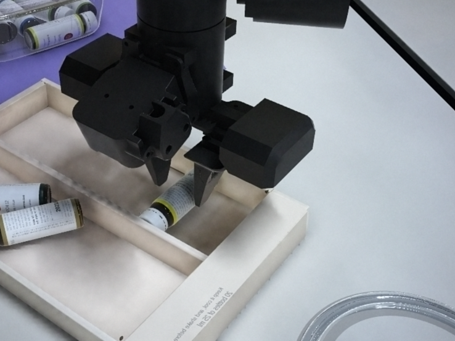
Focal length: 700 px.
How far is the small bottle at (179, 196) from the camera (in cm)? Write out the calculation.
True span ≈ 2.3 cm
Edges: (170, 186), (191, 209)
Apparent span = √((191 - 170)² + (209 - 186)²) = 31 px
Distance from the camera = focal length · true span / apparent span = 700 · 2.3 / 31 = 51.9 cm
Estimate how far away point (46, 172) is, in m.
0.551
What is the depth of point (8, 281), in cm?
47.5
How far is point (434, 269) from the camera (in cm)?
52.0
